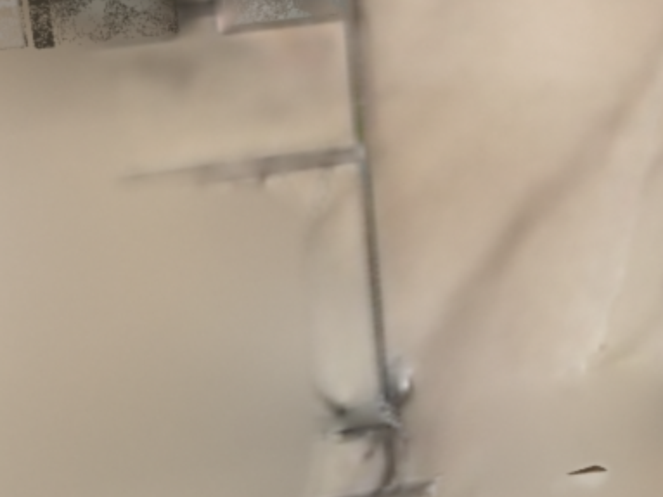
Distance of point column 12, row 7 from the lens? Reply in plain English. Estimated at 58.3 cm.
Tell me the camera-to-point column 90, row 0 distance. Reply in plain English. I'd say 59.2 cm.
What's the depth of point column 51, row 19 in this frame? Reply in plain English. The depth is 58.8 cm.
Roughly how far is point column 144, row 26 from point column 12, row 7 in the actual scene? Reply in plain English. About 5.5 cm, straight-line.
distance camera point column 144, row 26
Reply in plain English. Maybe 60.0 cm.
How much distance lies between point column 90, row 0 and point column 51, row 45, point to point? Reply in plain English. It's about 2.5 cm.
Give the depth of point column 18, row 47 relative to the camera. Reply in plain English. Somewhere near 58.7 cm.
